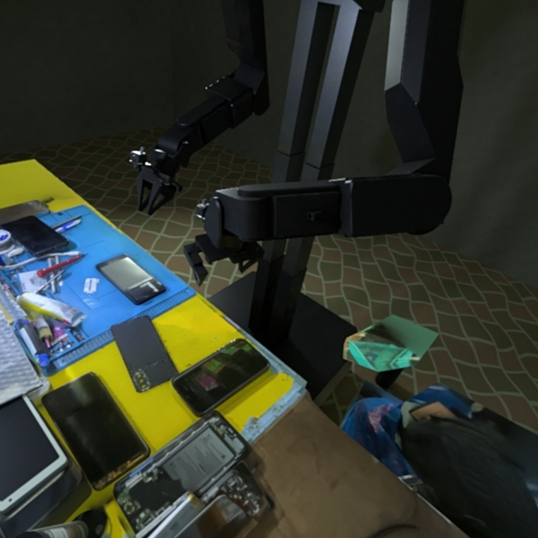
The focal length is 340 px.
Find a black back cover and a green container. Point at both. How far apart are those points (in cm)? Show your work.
Black back cover: at (140, 339), depth ≈ 62.2 cm
Green container: at (382, 344), depth ≈ 132.1 cm
Offset in the image plane ≈ 70.2 cm
Depth offset = 132.1 - 62.2 = 69.9 cm
Straight-line distance = √(offset in the image plane² + depth offset²) = √(70.2² + 69.9²) = 99.1 cm
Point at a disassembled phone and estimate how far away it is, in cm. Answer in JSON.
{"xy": [204, 449], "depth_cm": 47.9}
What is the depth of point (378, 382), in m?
1.516
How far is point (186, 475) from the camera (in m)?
0.451
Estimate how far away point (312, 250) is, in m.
2.267
